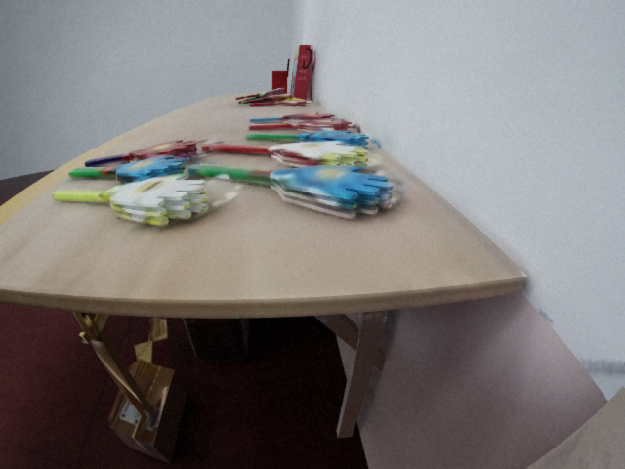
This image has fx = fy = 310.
Determine the additional camera distance of pixel (157,408) over pixel (272,186). (Unit: millimeters) Just the number.
Answer:
335
Depth of the hand clapper at (136,201) from the viewer in millimeters? Just the number.
Answer:
244
distance from camera to pixel (243,176) in millimeters? Just the number.
Answer:
339
What's the z-distance of pixel (311,135) from the camera in millimeters? Just the number.
Answer:
510
